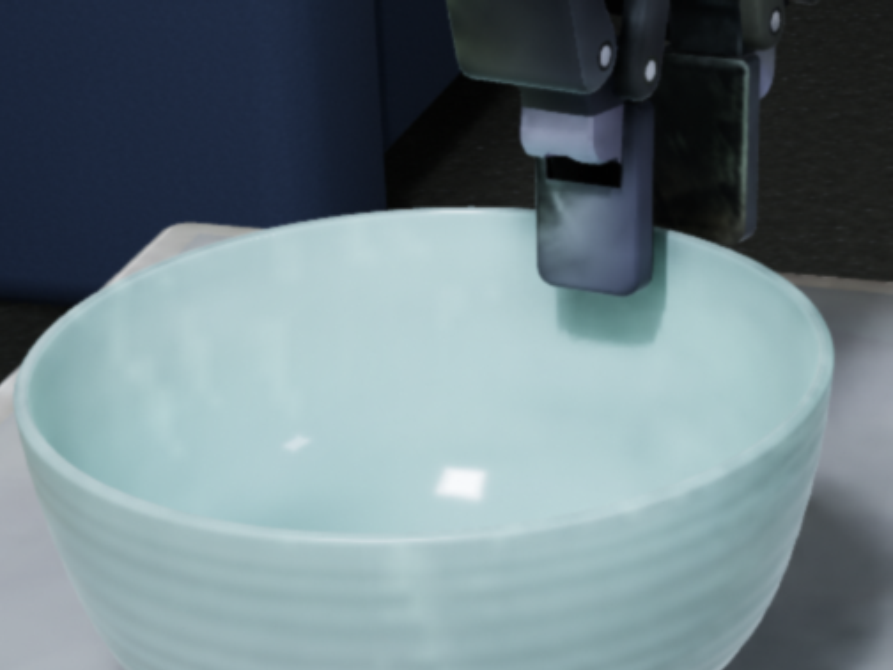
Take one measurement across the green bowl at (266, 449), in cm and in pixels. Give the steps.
Real size: about 13.4 cm
Opposite edges: (42, 513), (804, 513)
Apparent size = 804 - 42 = 762 px
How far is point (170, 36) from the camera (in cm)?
289.3
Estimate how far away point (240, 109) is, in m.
2.896
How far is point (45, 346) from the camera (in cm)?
86.5
